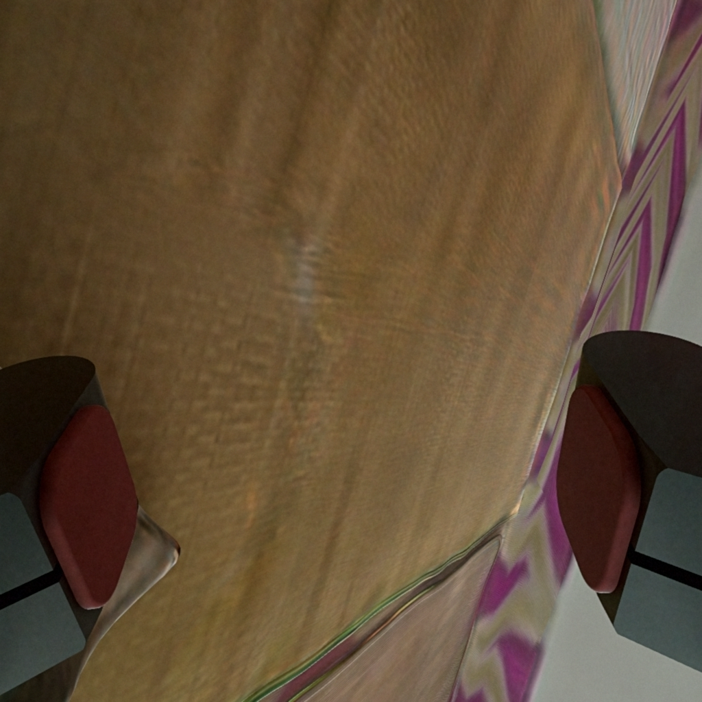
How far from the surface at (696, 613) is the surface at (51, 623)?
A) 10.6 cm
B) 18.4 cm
A
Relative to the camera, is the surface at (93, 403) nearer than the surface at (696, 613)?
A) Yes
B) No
B
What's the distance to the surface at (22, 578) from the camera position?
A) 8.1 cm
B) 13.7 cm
A
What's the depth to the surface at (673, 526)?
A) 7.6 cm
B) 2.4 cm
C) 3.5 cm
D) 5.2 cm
A
